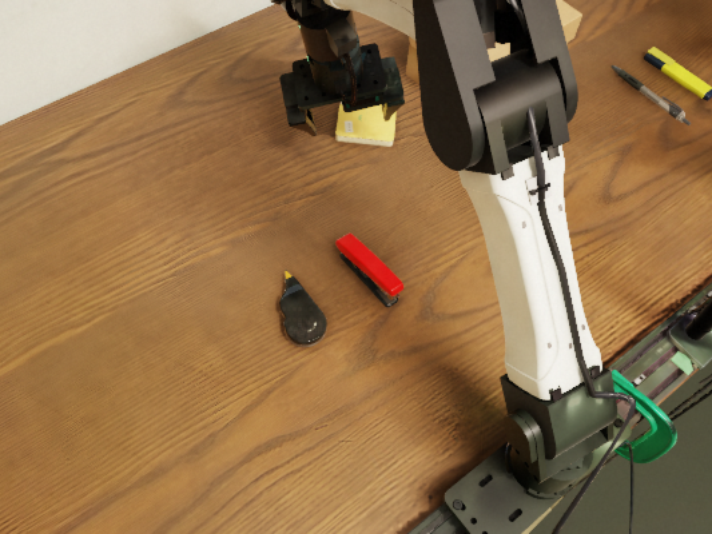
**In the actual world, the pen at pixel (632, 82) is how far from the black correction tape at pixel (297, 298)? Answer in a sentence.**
A string stretched from the pen at pixel (632, 82) to the black correction tape at pixel (297, 298) would measure 611 mm.

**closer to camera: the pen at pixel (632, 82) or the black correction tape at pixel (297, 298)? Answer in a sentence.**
When the pen at pixel (632, 82) and the black correction tape at pixel (297, 298) are compared by distance to the camera, the closer is the black correction tape.

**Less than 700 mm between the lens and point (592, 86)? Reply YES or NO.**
NO.

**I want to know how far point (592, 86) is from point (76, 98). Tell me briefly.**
The Euclidean distance from point (592, 86) to point (76, 98) measures 753 mm.

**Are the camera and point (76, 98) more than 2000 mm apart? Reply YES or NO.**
NO.

